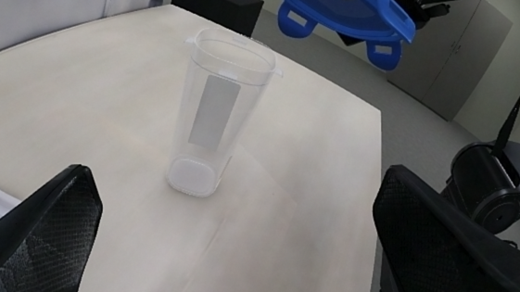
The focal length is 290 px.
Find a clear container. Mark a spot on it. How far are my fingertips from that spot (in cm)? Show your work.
Where the fingertips would meet: at (238, 193), depth ≈ 9.3 cm
Clear container: at (219, 93), depth ≈ 23.3 cm
Forward = object depth - fingertip depth = 23.3 - 9.3 = 14.0 cm
Right of the fingertips ≈ -1.2 cm
Down from the fingertips ≈ -5.2 cm
Distance = √(forward² + right² + down²) = √(14.0² + (-1.2)² + (-5.2)²) = 15.0 cm
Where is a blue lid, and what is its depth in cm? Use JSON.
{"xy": [374, 10], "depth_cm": 14.6}
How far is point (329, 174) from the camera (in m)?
0.43
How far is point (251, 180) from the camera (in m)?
0.37
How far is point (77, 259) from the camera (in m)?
0.08
